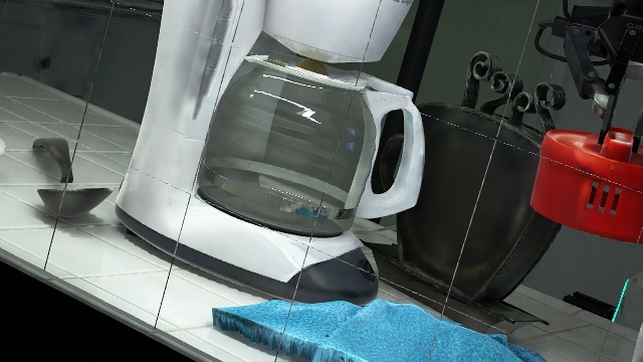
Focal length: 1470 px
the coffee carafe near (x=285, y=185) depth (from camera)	127 cm
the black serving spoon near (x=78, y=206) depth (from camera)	131 cm
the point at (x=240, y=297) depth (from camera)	125 cm
